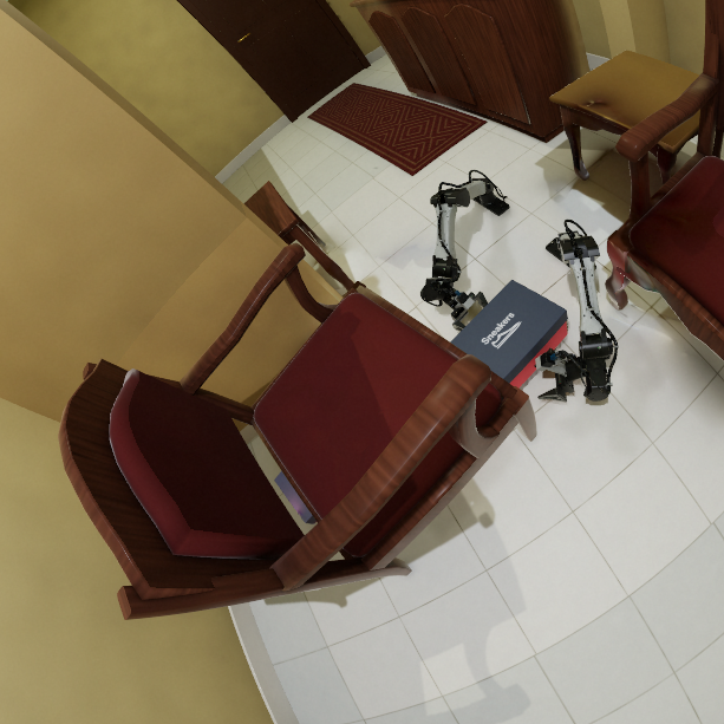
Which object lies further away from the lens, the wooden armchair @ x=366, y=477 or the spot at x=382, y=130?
It would be the spot at x=382, y=130.

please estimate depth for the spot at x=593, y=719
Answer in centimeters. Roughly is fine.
The camera is 54 cm from the spot at x=593, y=719.

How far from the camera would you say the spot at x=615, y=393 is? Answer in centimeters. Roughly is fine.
About 91 cm.

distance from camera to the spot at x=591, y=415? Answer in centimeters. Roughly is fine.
That's 93 cm.

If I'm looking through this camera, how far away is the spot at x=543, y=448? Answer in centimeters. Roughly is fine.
I'd estimate 97 cm.

